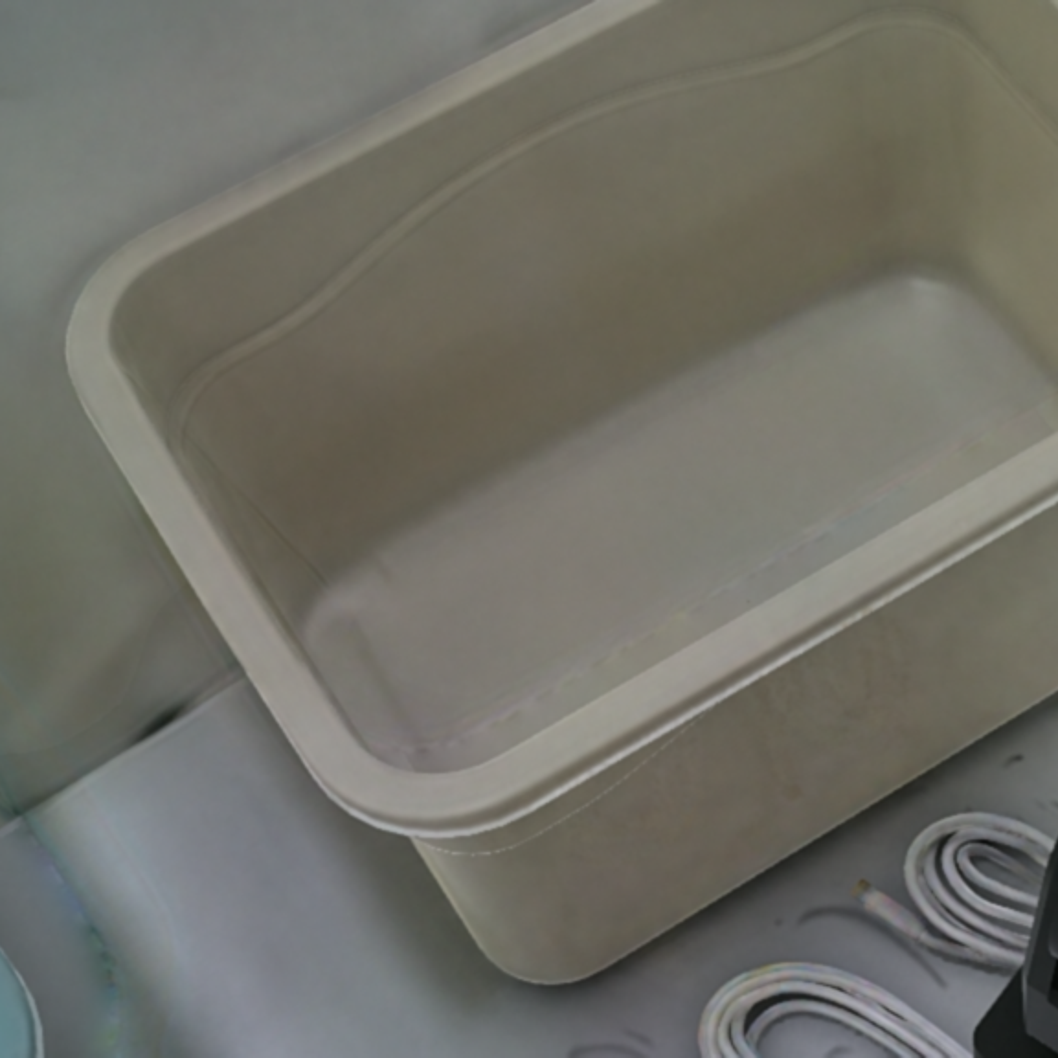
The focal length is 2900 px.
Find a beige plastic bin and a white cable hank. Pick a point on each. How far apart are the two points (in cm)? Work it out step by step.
Beige plastic bin: pixel (755, 535), depth ≈ 96.4 cm
White cable hank: pixel (715, 1031), depth ≈ 85.5 cm
Difference across the image ≈ 14.6 cm
Depth difference = 96.4 - 85.5 = 10.9 cm
Distance = sqrt(difference across the image^2 + depth difference^2) = sqrt(14.6^2 + 10.9^2) = 18.2 cm
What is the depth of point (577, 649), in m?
0.944
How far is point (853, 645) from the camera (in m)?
0.812
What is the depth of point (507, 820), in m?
0.739
